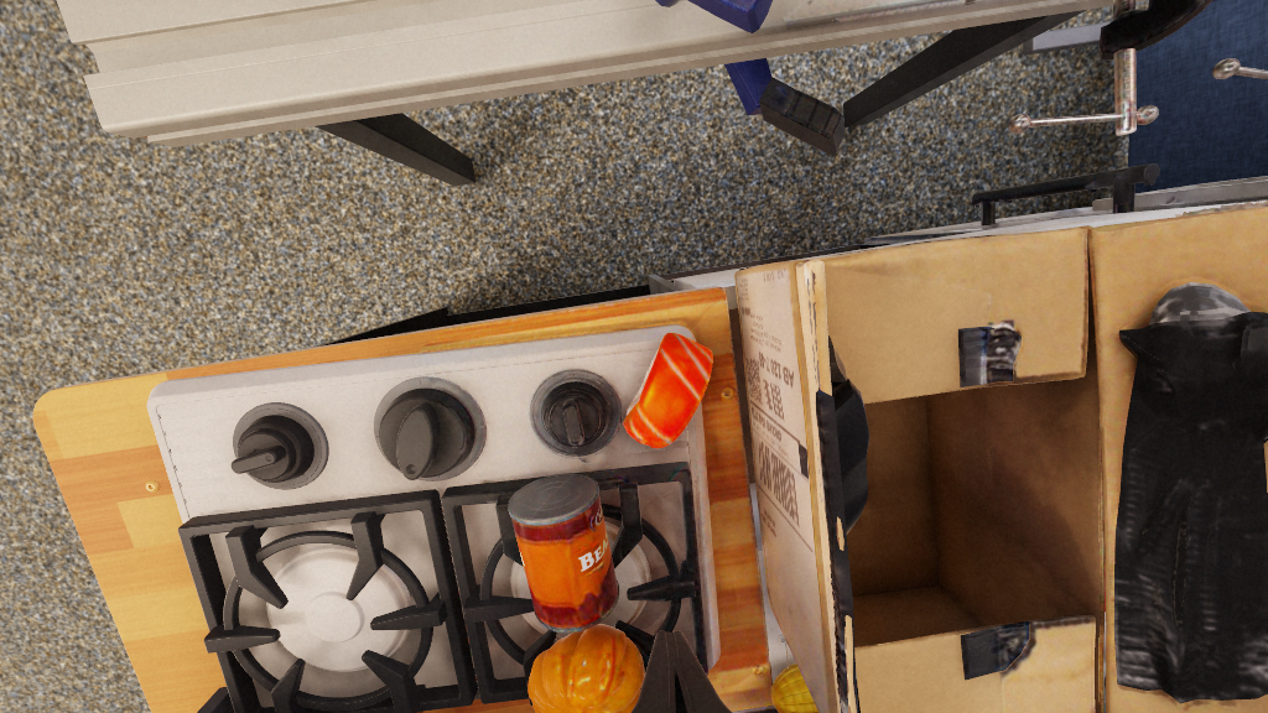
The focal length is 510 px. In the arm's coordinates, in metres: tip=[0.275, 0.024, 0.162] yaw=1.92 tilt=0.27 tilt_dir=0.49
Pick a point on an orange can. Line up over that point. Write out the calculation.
Orange can: at (560, 577)
Going straight down, the gripper lands at: (639, 433)
Offset right in the image ≈ -0.039 m
Offset up in the image ≈ -0.056 m
Image right, in the arm's axes = (cos(yaw), sin(yaw)) = (cos(1.92), sin(1.92)) = (-0.342, 0.940)
Image up, in the arm's axes = (-sin(yaw), cos(yaw)) = (-0.940, -0.342)
Move = offset right × image right + offset up × image up = -0.039 × (-0.342, 0.940) + (-0.056) × (-0.940, -0.342) = (0.066, -0.018) m
New position = tip + move = (0.275, 0.024) + (0.066, -0.018) = (0.341, 0.006) m
Distance to move = √(0.066² + (-0.018)²) = 0.068 m
Lined up already (within 0.02 m)? 0.068 ≥ 0.02, so no
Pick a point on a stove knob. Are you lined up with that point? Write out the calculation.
Stove knob: at (437, 442)
Going straight down, the gripper lands at: (639, 433)
Offset right in the image ≈ -0.106 m
Offset up in the image ≈ -0.005 m
Image right, in the arm's axes = (cos(yaw), sin(yaw)) = (cos(1.92), sin(1.92)) = (-0.342, 0.940)
Image up, in the arm's axes = (-sin(yaw), cos(yaw)) = (-0.940, -0.342)
Move = offset right × image right + offset up × image up = -0.106 × (-0.342, 0.940) + (-0.005) × (-0.940, -0.342) = (0.041, -0.098) m
New position = tip + move = (0.275, 0.024) + (0.041, -0.098) = (0.316, -0.074) m
Distance to move = √(0.041² + (-0.098)²) = 0.106 m
Lined up (within 0.02 m)? 0.106 ≥ 0.02, so no
